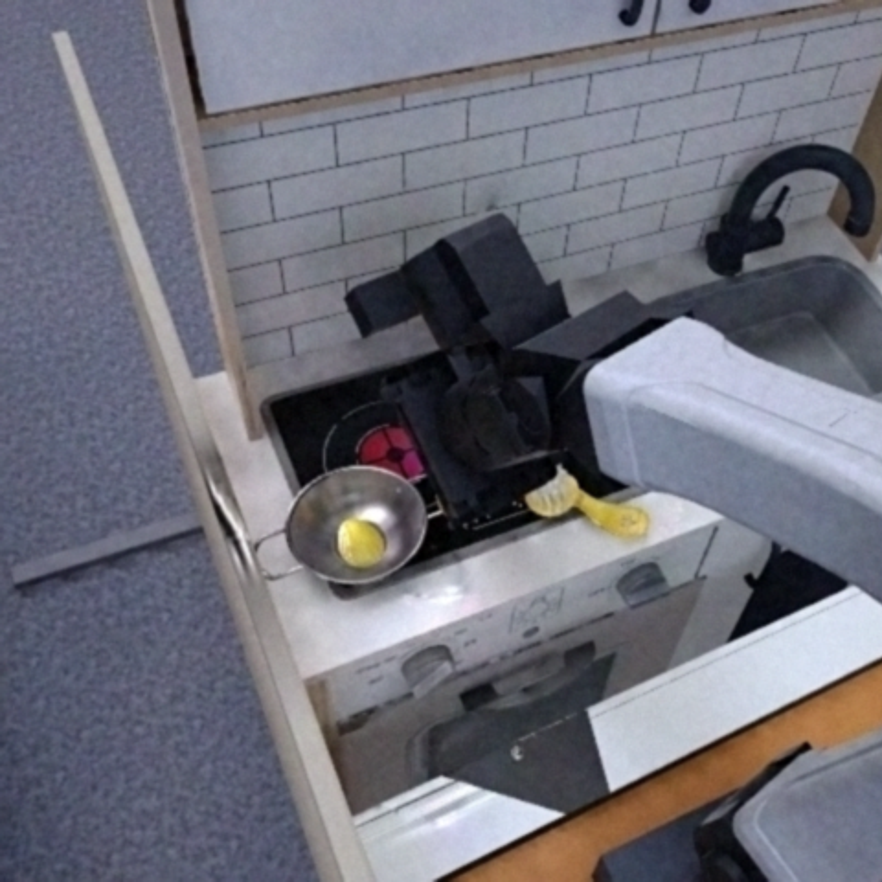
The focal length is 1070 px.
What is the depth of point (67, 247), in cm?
176.0
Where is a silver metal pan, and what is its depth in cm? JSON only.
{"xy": [335, 502], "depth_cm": 77.4}
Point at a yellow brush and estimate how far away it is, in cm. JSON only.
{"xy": [561, 500], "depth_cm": 79.1}
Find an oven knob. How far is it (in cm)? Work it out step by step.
Position in the image: (642, 581)
Endpoints: (621, 596), (663, 575)
Span in pixels = √((663 - 621)² + (596 - 575)²) = 47 px
Physical span ≈ 3.8 cm
Distance = focal length · physical span / span in pixels = 1070 · 3.8 / 47 = 86.5 cm
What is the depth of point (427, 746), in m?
0.922
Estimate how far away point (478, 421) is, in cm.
55.6
